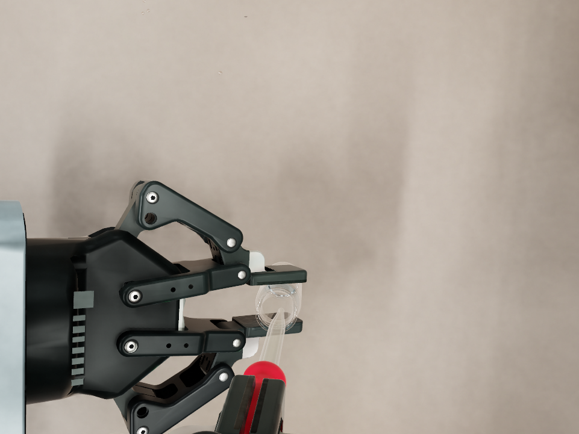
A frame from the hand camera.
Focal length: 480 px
the point at 0,207 distance from lens (m): 0.14
viewer distance to the point at 118,170 (m): 0.36
depth to the point at 391,13 (m): 0.34
